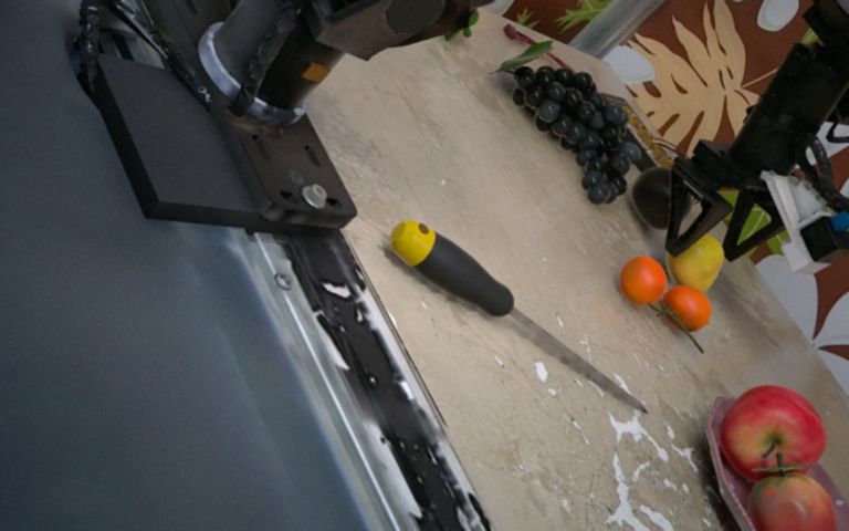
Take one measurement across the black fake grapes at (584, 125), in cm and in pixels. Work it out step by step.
Physical span ≈ 15.1 cm
Edges: (525, 51), (623, 175)
Apparent span = sqrt((623 - 525)^2 + (175 - 51)^2) = 158 px
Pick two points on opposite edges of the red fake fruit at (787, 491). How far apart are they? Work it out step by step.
Physical span ≈ 4.9 cm
Edges: (751, 491), (826, 491)
Apparent span = 826 - 751 = 75 px
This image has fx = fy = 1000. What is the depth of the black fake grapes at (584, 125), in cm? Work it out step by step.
Distance from the camera = focal length * physical span / apparent span = 1000 * 15.1 / 158 = 95.6 cm
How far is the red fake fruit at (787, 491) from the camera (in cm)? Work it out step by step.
Distance from the camera = focal length * physical span / apparent span = 1000 * 4.9 / 75 = 65.3 cm
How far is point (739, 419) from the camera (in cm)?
71.8
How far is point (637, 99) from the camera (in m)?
1.299
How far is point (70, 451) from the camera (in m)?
0.370
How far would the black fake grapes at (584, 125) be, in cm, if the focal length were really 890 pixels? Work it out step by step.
Distance from the camera = focal length * physical span / apparent span = 890 * 15.1 / 158 = 85.1 cm
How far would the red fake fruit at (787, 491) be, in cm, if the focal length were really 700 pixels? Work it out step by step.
Distance from the camera = focal length * physical span / apparent span = 700 * 4.9 / 75 = 45.7 cm
